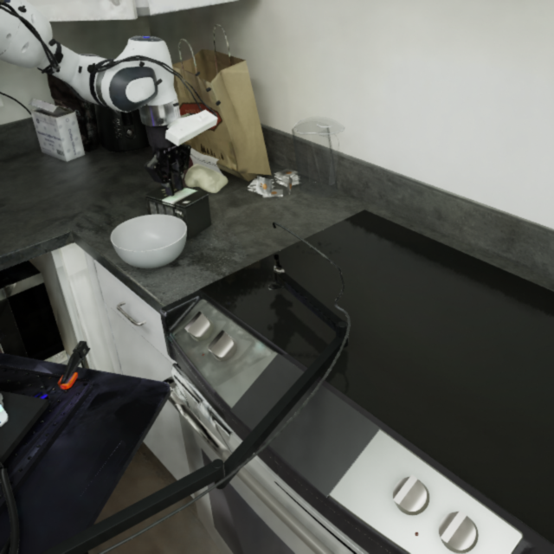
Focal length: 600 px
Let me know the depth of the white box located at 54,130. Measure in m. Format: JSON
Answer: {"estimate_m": 1.85}
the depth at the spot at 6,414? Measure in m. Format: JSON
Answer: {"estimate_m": 1.02}
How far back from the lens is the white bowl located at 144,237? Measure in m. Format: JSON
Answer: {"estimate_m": 1.43}
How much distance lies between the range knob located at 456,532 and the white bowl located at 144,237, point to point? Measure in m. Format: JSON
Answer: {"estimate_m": 0.96}
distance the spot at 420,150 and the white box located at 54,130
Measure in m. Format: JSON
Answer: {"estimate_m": 1.13}
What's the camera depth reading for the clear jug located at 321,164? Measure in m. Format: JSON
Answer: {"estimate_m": 1.56}
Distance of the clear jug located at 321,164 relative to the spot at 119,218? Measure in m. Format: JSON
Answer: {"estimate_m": 0.54}
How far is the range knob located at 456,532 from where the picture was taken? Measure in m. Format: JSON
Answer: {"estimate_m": 0.76}
